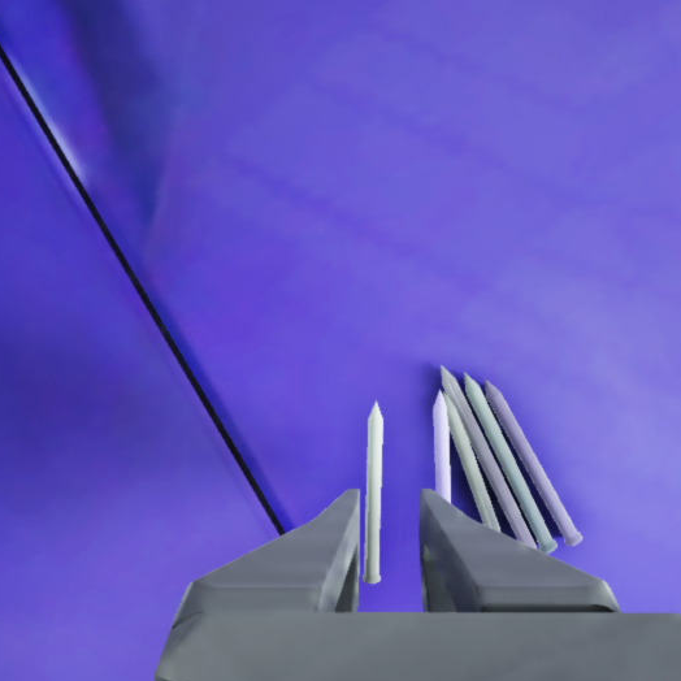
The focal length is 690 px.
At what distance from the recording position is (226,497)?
0.617 feet

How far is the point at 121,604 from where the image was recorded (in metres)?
0.193

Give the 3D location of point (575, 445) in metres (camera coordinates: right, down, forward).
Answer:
(0.064, 0.028, 0.182)

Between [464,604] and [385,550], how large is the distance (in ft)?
0.294

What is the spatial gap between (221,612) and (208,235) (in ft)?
0.375

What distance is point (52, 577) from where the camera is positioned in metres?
0.193

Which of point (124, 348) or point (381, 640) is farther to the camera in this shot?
point (124, 348)

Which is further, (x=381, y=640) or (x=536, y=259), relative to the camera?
(x=536, y=259)

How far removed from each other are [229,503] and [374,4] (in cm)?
13.3

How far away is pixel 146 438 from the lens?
18.8 cm

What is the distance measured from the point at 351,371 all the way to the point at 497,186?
0.198ft

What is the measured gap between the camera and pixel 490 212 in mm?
177

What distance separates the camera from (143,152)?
18.1 centimetres

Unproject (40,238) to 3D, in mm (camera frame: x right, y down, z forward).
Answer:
(-77, -26, 184)

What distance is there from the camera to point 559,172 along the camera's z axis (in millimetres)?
175

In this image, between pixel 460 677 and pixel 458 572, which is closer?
pixel 460 677

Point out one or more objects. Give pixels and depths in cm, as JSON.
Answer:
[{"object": "nail", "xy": [373, 549], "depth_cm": 18.3}]

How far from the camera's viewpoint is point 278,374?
0.184m
